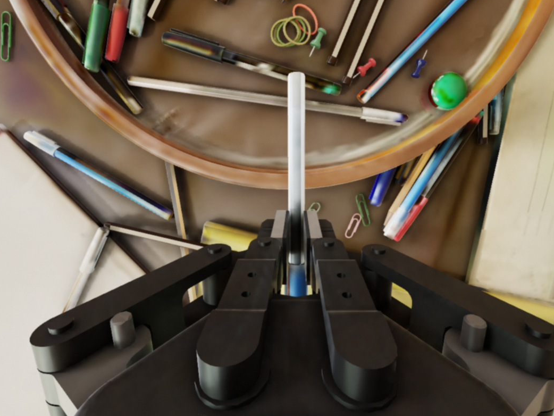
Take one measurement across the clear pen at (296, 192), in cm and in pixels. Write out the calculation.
True span: about 9.8 cm
Edge pixels: (296, 71), (296, 264)
Span in pixels = 264 - 71 = 193 px
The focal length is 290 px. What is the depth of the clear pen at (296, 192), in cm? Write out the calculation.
Distance from the camera = focal length * true span / span in pixels = 290 * 9.8 / 193 = 14.7 cm
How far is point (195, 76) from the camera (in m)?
0.243
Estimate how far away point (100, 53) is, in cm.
22.5
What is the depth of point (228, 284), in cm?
7.9
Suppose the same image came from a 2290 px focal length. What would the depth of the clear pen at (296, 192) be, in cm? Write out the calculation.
Distance from the camera = focal length * true span / span in pixels = 2290 * 9.8 / 193 = 116.3 cm
